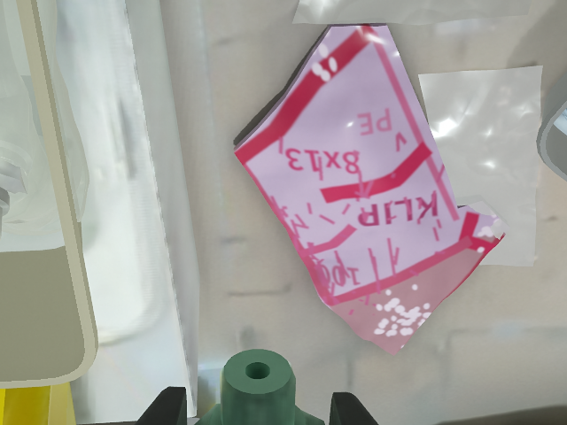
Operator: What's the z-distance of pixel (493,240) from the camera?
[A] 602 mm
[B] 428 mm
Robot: [B] 428 mm
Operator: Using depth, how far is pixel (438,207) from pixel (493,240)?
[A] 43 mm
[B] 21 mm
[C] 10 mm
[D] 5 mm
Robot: [A] 43 mm
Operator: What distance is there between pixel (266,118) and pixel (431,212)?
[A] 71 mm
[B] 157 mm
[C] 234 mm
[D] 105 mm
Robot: [D] 105 mm
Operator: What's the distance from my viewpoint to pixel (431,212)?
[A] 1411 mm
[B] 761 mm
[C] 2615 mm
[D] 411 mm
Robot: [D] 411 mm
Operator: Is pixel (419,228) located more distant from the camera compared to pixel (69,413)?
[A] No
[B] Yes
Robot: [B] Yes
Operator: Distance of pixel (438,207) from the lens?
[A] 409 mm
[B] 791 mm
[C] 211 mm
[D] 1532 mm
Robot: [A] 409 mm
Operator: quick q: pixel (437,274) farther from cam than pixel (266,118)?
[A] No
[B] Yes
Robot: [B] Yes
